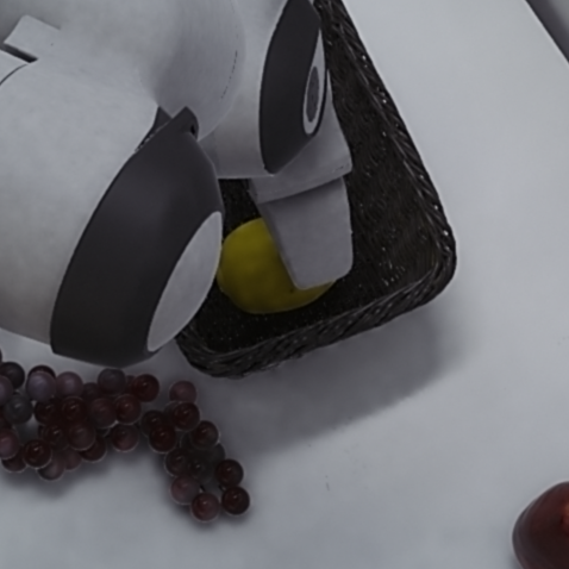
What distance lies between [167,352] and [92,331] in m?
0.673

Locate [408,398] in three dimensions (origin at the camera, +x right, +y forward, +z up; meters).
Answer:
(0.082, 1.789, -0.075)

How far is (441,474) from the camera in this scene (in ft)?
5.806

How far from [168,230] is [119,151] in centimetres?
4.1

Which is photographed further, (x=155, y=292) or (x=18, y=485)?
(x=18, y=485)

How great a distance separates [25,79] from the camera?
114.6cm

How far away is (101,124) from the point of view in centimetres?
114.0

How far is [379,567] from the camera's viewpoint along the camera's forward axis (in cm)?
174.6

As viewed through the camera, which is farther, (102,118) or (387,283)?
(387,283)

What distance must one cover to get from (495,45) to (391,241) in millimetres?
180

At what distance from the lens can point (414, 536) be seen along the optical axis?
1.754m

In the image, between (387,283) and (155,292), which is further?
(387,283)

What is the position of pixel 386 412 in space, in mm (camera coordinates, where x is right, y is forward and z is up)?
(67, 1786, -84)

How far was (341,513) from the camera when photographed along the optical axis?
1760mm

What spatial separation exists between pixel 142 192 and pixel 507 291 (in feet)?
2.391

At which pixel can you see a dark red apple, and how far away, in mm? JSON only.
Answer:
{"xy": [548, 542], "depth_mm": 1682}

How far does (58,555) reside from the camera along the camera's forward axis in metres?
1.749

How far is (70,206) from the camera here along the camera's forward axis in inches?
43.97
